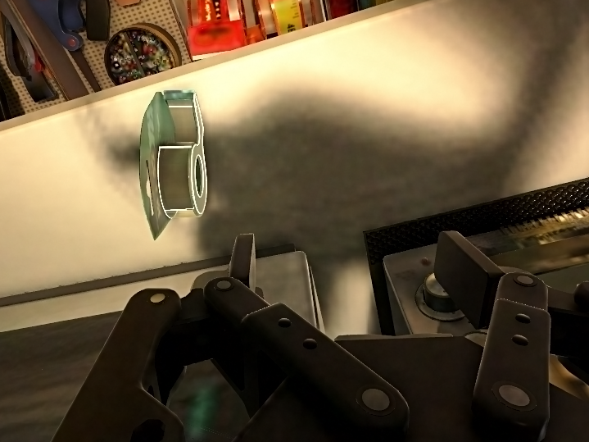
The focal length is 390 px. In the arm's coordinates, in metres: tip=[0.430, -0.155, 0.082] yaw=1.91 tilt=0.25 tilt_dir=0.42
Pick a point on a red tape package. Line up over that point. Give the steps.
Red tape package: at (214, 34)
Spot straight below the gripper: (302, 107)
Gap right in the image ≈ -0.077 m
Gap up in the image ≈ 0.035 m
Image right, in the arm's axes = (cos(yaw), sin(yaw)) = (cos(1.91), sin(1.91)) = (-0.333, 0.943)
Image up, in the arm's axes = (-sin(yaw), cos(yaw)) = (-0.943, -0.333)
Move = gap right * image right + gap up * image up = -0.077 * (-0.333, 0.943) + 0.035 * (-0.943, -0.333) = (-0.007, -0.084) m
Goal = tip + move = (0.430, -0.155) + (-0.007, -0.084) = (0.423, -0.239) m
Distance to move = sqrt((-0.007)^2 + (-0.084)^2) = 0.084 m
Lined up before the move (within 0.02 m)? 0.084 >= 0.02, so no
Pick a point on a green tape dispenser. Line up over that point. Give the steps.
Green tape dispenser: at (183, 170)
Spot straight below the gripper: (302, 107)
Gap right in the image ≈ -0.087 m
Gap up in the image ≈ -0.019 m
Image right, in the arm's axes = (cos(yaw), sin(yaw)) = (cos(1.91), sin(1.91)) = (-0.333, 0.943)
Image up, in the arm's axes = (-sin(yaw), cos(yaw)) = (-0.943, -0.333)
Move = gap right * image right + gap up * image up = -0.087 * (-0.333, 0.943) + (-0.019) * (-0.943, -0.333) = (0.047, -0.076) m
Goal = tip + move = (0.430, -0.155) + (0.047, -0.076) = (0.477, -0.231) m
Distance to move = sqrt(0.047^2 + (-0.076)^2) = 0.089 m
Lined up before the move (within 0.02 m)? 0.089 >= 0.02, so no
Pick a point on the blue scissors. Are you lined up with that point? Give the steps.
Blue scissors: at (61, 11)
Spot straight below the gripper: (302, 107)
Gap right in the image ≈ -0.252 m
Gap up in the image ≈ 0.046 m
Image right, in the arm's axes = (cos(yaw), sin(yaw)) = (cos(1.91), sin(1.91)) = (-0.333, 0.943)
Image up, in the arm's axes = (-sin(yaw), cos(yaw)) = (-0.943, -0.333)
Move = gap right * image right + gap up * image up = -0.252 * (-0.333, 0.943) + 0.046 * (-0.943, -0.333) = (0.041, -0.253) m
Goal = tip + move = (0.430, -0.155) + (0.041, -0.253) = (0.471, -0.408) m
Distance to move = sqrt(0.041^2 + (-0.253)^2) = 0.256 m
Lined up (within 0.02 m)? 0.256 >= 0.02, so no
